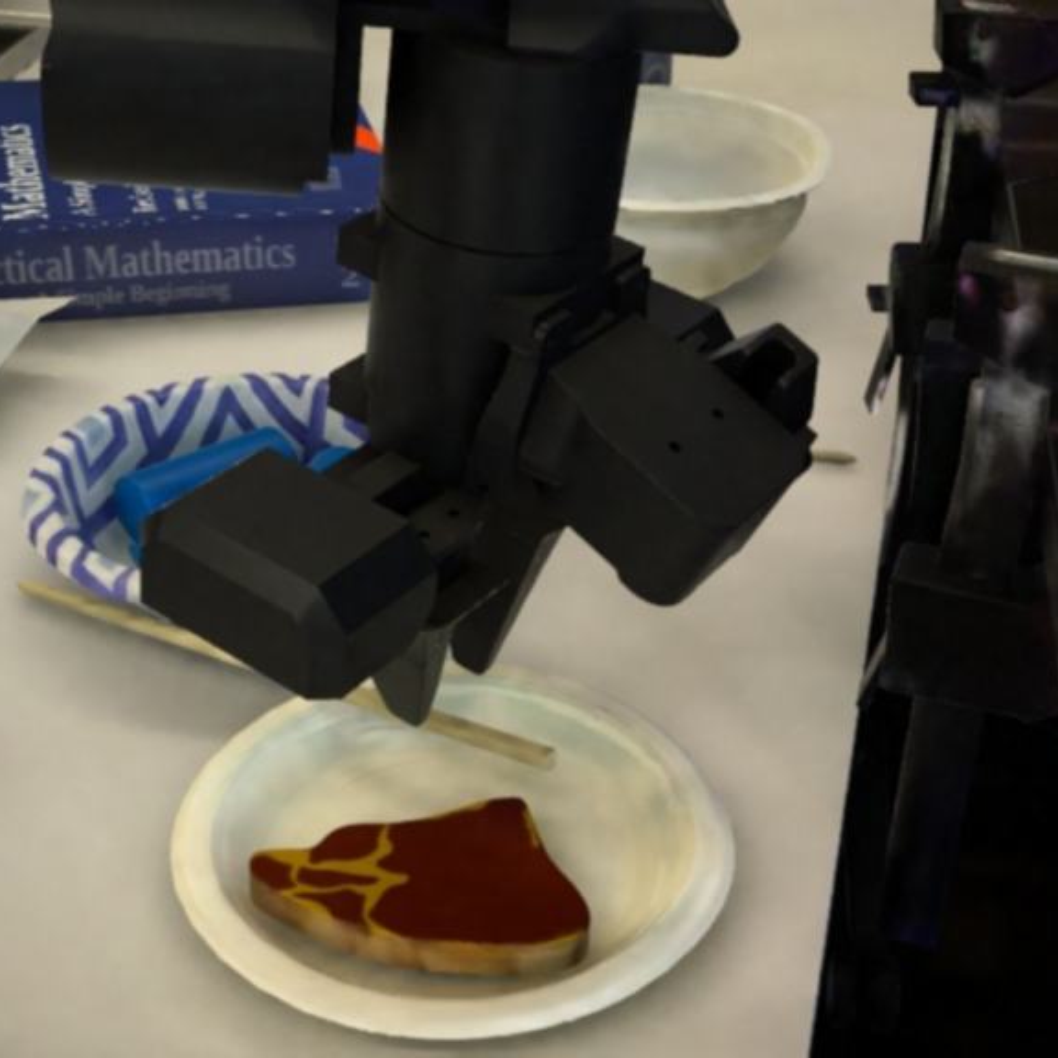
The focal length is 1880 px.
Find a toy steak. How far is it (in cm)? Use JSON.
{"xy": [438, 878], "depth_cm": 50.3}
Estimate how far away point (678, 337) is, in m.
0.52
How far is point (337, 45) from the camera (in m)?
0.41
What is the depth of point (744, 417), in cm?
45.6
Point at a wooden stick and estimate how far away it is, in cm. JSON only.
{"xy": [45, 594], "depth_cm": 62.5}
